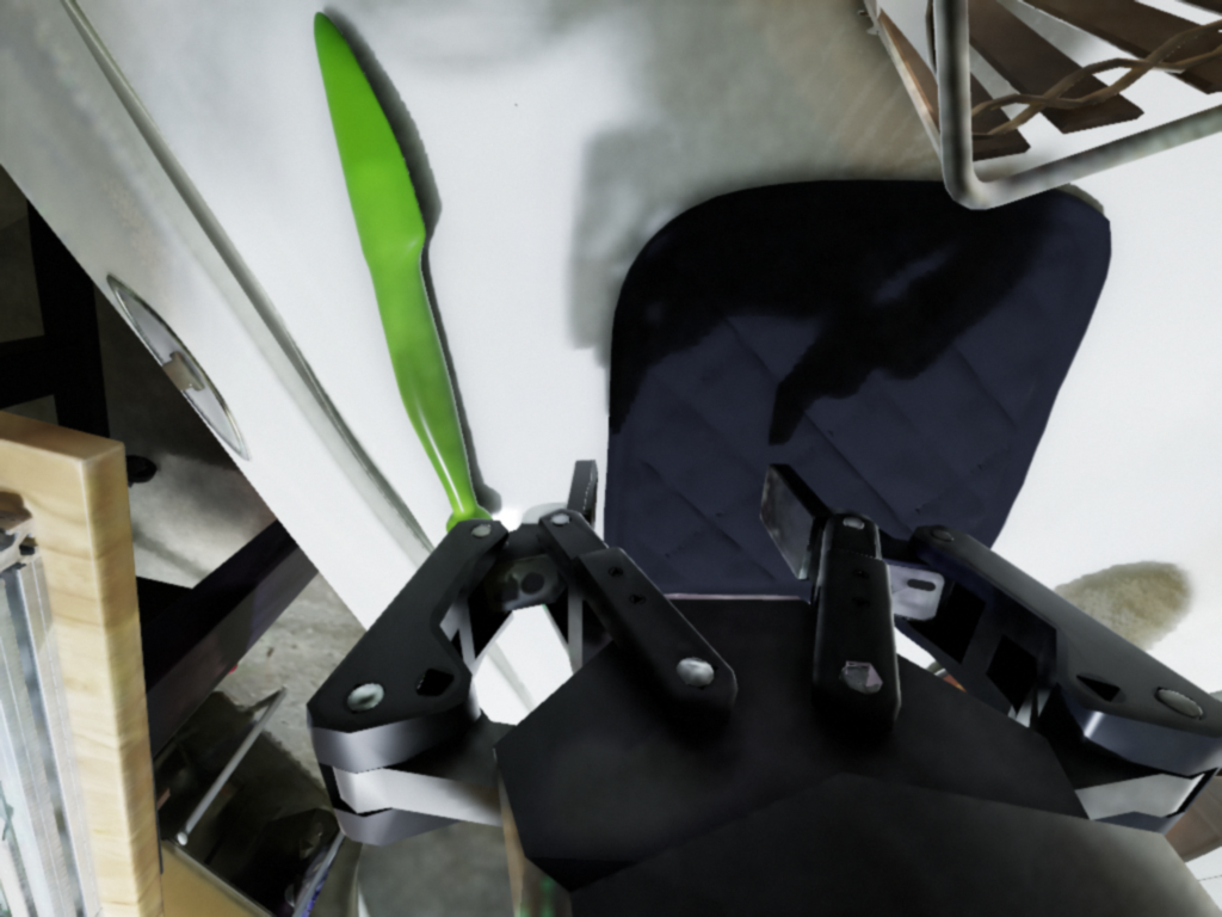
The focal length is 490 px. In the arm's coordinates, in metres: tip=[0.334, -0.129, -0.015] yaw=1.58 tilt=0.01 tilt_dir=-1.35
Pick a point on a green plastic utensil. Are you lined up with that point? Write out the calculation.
Green plastic utensil: at (377, 152)
Spot straight below the gripper: (671, 456)
Gap right in the picture ≈ -0.098 m
Gap up in the picture ≈ 0.100 m
Picture right, in the arm's axes = (cos(yaw), sin(yaw)) = (cos(1.58), sin(1.58)) = (-0.009, 1.000)
Picture up, in the arm's axes = (-sin(yaw), cos(yaw)) = (-1.000, -0.009)
Move = gap right * picture right + gap up * picture up = -0.098 * (-0.009, 1.000) + 0.100 * (-1.000, -0.009) = (-0.099, -0.099) m
New position = tip + move = (0.334, -0.129) + (-0.099, -0.099) = (0.235, -0.228) m
Length of the move = sqrt((-0.099)^2 + (-0.099)^2) = 0.140 m
Lined up (within 0.02 m)? 0.140 >= 0.02, so no
